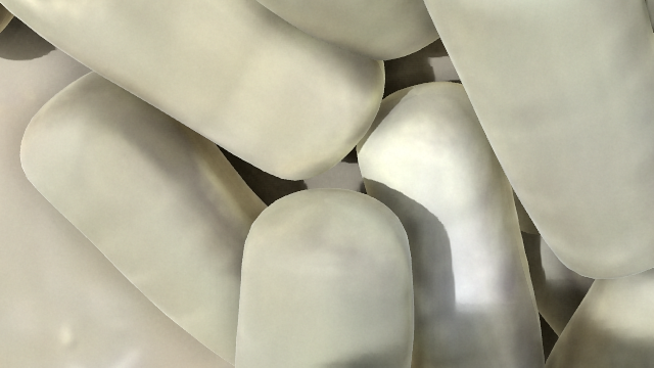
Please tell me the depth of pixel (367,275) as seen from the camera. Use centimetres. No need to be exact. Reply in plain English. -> Roughly 10cm from the viewpoint.
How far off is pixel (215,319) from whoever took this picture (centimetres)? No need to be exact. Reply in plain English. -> The camera is 13cm from pixel (215,319).
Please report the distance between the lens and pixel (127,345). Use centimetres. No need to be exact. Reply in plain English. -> Maybe 16cm.
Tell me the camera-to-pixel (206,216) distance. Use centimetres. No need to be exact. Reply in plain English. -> Pixel (206,216) sits about 12cm away.
